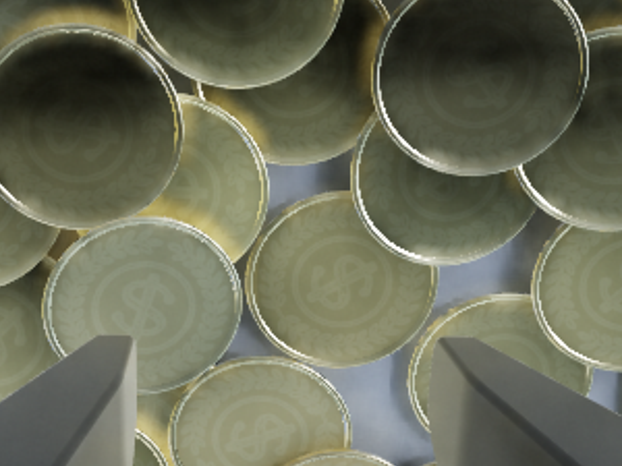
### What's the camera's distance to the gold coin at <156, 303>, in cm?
16.8

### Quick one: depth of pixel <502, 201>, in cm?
17.1

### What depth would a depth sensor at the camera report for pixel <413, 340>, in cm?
18.3

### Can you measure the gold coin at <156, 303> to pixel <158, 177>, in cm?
2.2

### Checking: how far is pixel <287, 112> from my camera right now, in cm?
16.3

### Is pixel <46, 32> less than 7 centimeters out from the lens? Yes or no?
No

